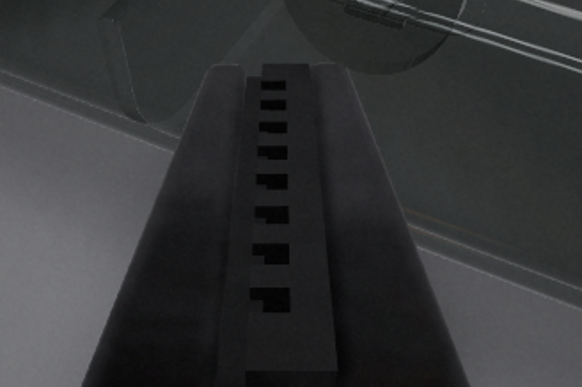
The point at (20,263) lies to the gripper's left.
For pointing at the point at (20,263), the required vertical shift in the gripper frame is down.
